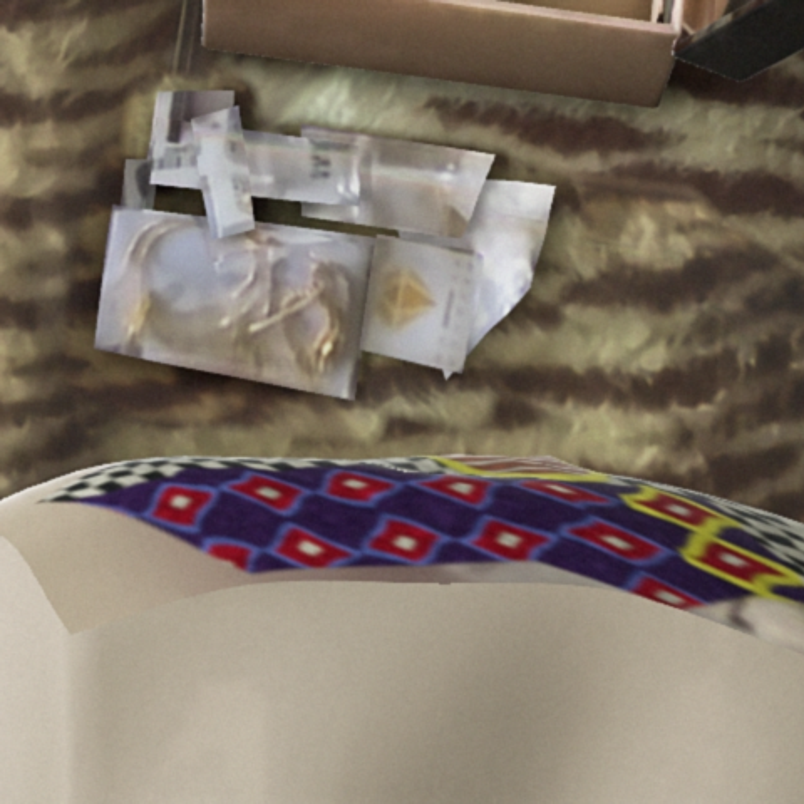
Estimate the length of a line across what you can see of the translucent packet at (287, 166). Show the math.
Actual size ≈ 3.5 cm
Edges: (248, 162), (359, 175)
Apparent size = √((359 − 248)² + (175 − 162)²) = 112 px
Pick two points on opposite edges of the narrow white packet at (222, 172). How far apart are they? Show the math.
Actual size ≈ 1.5 cm
Edges: (199, 176), (247, 168)
Apparent size = √((247 − 199)² + (176 − 168)²) = 49 px
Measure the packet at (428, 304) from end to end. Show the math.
Actual size ≈ 3.5 cm
Edges: (367, 294), (477, 313)
Apparent size = √((477 − 367)² + (313 − 294)²) = 112 px
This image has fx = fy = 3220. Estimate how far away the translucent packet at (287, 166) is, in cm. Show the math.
Depth = focal length × actual size / apparent size = 3220 × 3.5 / 112 = 100.6 cm
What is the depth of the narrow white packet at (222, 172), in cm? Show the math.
Depth = focal length × actual size / apparent size = 3220 × 1.5 / 49 = 98.6 cm
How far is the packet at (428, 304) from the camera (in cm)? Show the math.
Depth = focal length × actual size / apparent size = 3220 × 3.5 / 112 = 100.6 cm
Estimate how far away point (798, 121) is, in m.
1.047
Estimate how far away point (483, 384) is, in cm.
100.4
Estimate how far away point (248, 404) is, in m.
0.994
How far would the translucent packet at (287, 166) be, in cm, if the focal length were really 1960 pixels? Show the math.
Depth = focal length × actual size / apparent size = 1960 × 3.5 / 112 = 61.2 cm
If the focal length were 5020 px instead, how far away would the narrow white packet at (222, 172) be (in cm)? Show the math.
Depth = focal length × actual size / apparent size = 5020 × 1.5 / 49 = 153.7 cm
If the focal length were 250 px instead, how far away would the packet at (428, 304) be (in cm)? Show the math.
Depth = focal length × actual size / apparent size = 250 × 3.5 / 112 = 7.8 cm
